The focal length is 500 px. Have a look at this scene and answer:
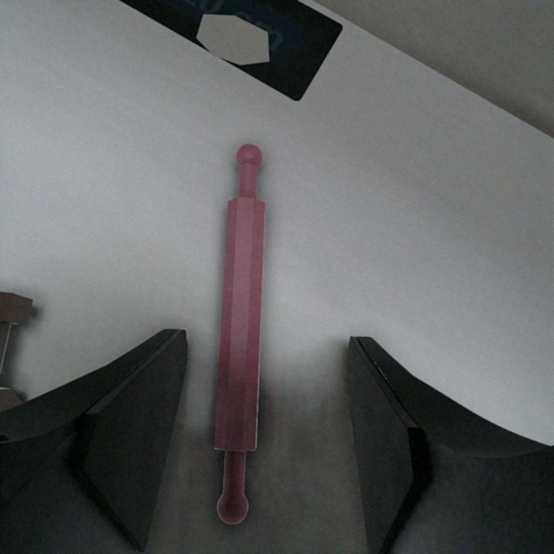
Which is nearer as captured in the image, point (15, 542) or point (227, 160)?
point (15, 542)

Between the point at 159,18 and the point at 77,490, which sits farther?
the point at 159,18

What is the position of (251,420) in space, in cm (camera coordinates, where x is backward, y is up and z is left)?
(-14.7, -4.2, 0.7)

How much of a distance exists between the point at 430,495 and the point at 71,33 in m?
0.19

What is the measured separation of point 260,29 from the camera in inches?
7.23

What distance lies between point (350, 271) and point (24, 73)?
137mm

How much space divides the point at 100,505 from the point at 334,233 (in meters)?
0.11

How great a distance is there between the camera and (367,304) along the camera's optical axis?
0.16 m

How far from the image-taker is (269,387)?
0.16m

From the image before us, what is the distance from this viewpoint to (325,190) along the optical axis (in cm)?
17.2

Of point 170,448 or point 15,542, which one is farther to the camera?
point 170,448

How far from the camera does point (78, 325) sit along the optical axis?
163 mm

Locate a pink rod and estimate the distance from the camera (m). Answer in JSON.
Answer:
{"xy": [245, 349], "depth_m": 0.149}

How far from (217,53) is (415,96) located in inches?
2.86

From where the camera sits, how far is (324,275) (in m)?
0.17

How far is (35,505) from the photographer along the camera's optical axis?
0.07 metres

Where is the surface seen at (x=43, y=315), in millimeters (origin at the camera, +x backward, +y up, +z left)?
(-164, -12, 76)

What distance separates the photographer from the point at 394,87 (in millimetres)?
179
